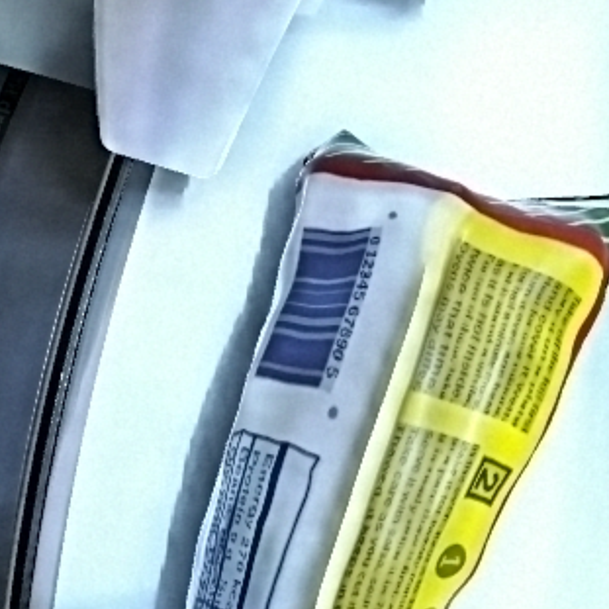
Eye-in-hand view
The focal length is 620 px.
- What's the distance to the plastic package at pixel (441, 374) from the camera position?
- 9.8 cm
- Could you estimate how far the point at (292, 286) is from the camera?
- 11.8 cm
- What is the distance between the camera and the point at (47, 181)?
- 16.9 cm
